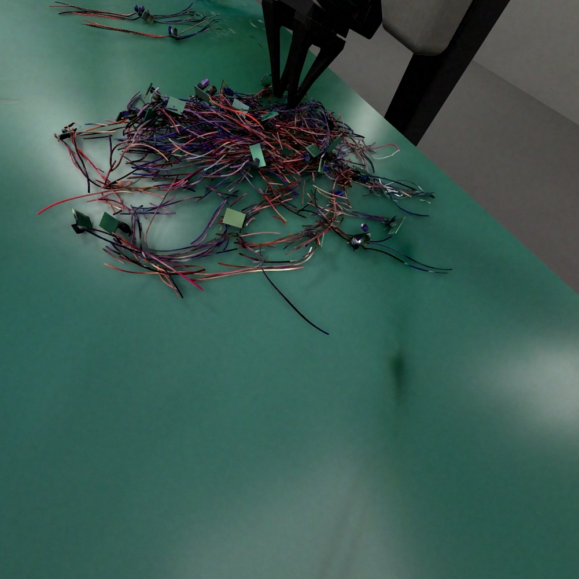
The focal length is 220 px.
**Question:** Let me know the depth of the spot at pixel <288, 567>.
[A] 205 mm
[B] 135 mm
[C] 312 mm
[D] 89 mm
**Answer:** B

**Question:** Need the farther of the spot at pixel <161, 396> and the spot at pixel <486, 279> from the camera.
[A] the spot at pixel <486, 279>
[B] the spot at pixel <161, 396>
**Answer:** A

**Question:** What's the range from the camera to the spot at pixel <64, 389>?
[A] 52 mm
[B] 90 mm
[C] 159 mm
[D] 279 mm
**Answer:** C

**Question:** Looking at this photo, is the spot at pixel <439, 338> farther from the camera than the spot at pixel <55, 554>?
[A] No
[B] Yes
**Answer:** B

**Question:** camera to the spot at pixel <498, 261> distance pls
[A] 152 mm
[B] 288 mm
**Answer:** B

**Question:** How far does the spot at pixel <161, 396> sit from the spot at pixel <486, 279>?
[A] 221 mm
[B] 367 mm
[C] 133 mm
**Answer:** B

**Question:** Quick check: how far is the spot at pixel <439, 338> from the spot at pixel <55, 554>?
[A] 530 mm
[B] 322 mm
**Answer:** B

